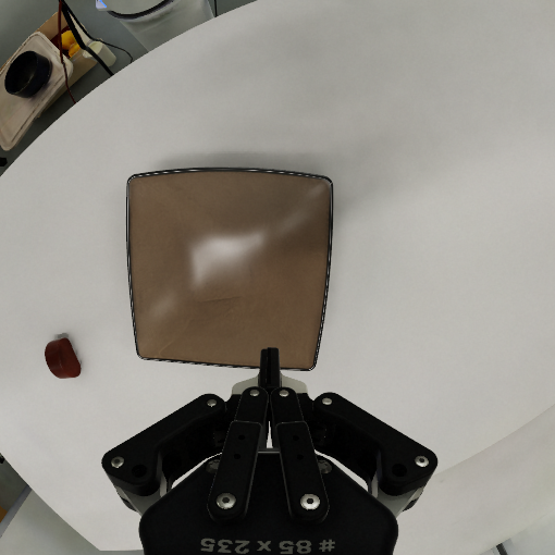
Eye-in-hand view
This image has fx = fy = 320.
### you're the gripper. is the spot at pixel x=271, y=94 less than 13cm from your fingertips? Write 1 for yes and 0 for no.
0

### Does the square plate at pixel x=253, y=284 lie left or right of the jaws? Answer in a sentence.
Horizontally, the square plate at pixel x=253, y=284 is offset from the gripper to the left.

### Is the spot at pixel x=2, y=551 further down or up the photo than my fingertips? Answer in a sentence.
In the photo, the spot at pixel x=2, y=551 appears further down.

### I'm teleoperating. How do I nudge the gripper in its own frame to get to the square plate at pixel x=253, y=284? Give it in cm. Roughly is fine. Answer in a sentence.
The gripper should go 2cm to the left, 2cm down and 18cm forward.

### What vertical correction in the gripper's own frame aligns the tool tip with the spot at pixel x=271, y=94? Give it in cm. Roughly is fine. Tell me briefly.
Move the gripper 20cm up.

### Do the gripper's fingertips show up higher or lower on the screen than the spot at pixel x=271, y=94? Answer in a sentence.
In the image, the gripper's fingertips appear lower than the spot at pixel x=271, y=94.

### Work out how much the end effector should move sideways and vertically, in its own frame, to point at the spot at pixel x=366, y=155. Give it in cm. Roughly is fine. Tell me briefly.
Move 11cm to the right and 13cm up.

